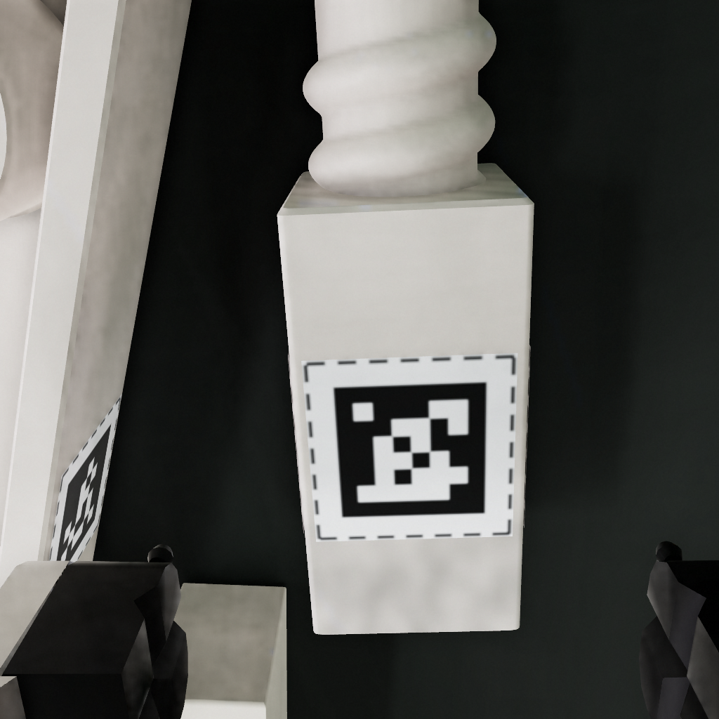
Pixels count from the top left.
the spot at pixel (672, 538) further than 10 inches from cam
no

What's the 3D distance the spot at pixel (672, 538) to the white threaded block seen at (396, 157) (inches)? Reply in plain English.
A string stretched from the spot at pixel (672, 538) to the white threaded block seen at (396, 157) would measure 3.6 inches.

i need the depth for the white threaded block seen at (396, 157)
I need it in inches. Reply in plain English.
The white threaded block seen at (396, 157) sits 3.6 inches from the camera.

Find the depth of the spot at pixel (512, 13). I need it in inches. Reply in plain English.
The camera is separated from the spot at pixel (512, 13) by 4.4 inches.

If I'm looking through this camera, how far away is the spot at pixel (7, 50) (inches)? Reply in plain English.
The camera is separated from the spot at pixel (7, 50) by 3.5 inches.

